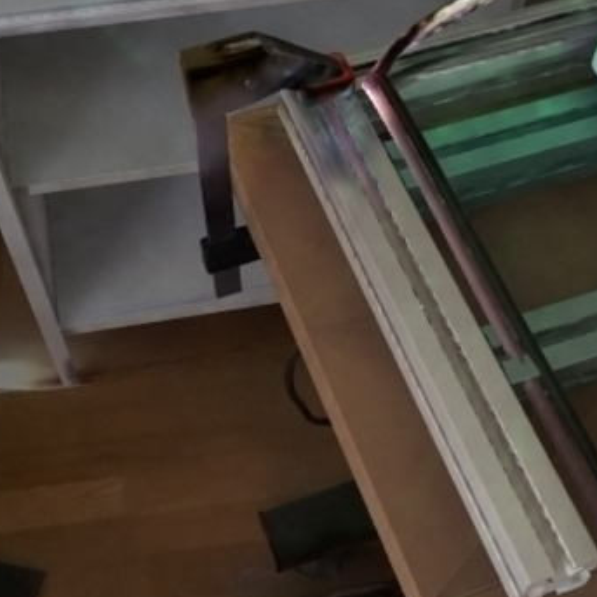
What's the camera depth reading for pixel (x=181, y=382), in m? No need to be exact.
1.4 m.
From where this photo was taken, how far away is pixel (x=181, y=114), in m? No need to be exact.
1.2 m.
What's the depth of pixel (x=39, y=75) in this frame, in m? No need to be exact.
1.2 m.
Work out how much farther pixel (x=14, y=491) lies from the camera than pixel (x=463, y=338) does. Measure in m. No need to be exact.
0.8 m.
